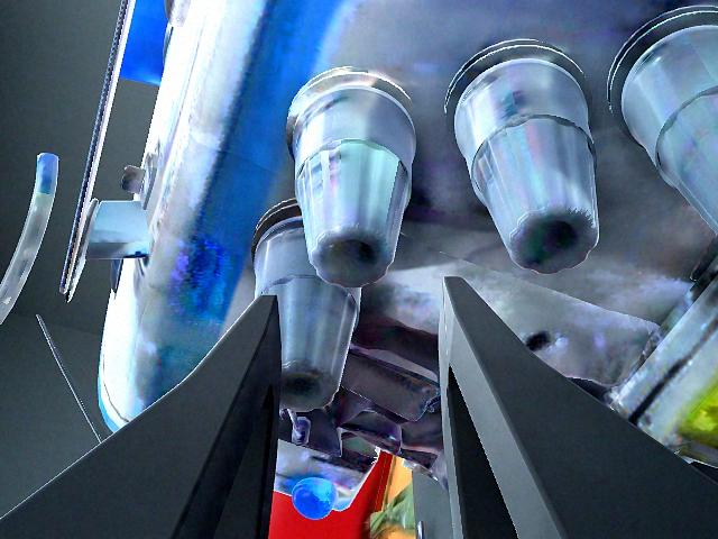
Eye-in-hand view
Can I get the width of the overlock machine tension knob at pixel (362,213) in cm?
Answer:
2.2 centimeters
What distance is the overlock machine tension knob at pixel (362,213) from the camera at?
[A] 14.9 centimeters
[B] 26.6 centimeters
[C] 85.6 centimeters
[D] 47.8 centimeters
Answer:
A
